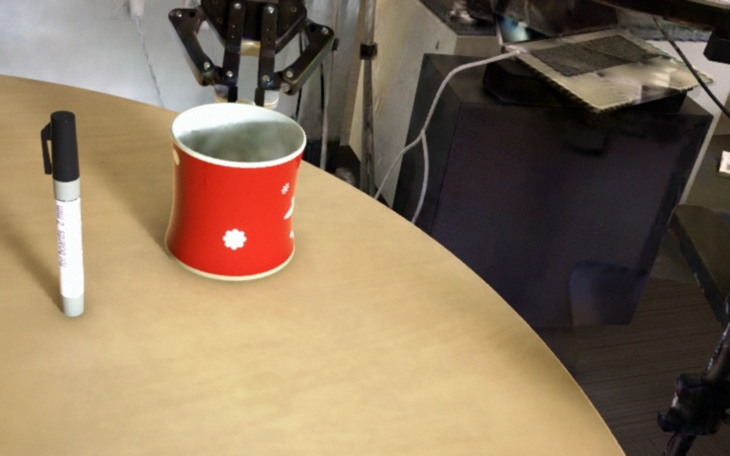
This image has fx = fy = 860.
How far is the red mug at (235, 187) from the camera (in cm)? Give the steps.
Actual size ≈ 13.2 cm
Edge pixels: (231, 280), (239, 99)
Size in the image = √((239 − 231)² + (280 − 99)²) = 181 px
Distance from the camera = focal length × actual size / size in the image = 860 × 13.2 / 181 = 62.7 cm
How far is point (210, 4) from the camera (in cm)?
67.8
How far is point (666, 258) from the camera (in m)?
2.162
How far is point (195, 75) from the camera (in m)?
0.679
